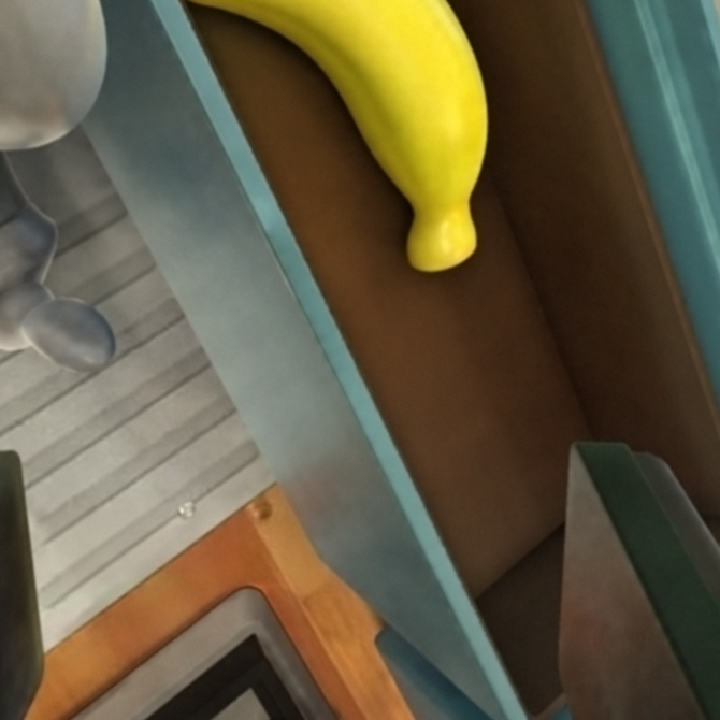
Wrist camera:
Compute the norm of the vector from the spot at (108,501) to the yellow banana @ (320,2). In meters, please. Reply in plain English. Close to 0.189 m.
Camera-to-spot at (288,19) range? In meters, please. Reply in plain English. It's roughly 0.199 m from the lens.
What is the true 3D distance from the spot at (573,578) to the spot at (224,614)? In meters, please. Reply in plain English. About 0.283 m apart.
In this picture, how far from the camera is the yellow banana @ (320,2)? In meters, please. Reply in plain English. The camera is 0.193 m from the yellow banana @ (320,2).
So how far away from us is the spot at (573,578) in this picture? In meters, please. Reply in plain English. About 0.084 m from the camera.
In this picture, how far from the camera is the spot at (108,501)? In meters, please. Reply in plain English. About 0.331 m from the camera.
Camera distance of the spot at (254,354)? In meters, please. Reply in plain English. I'd say 0.240 m.
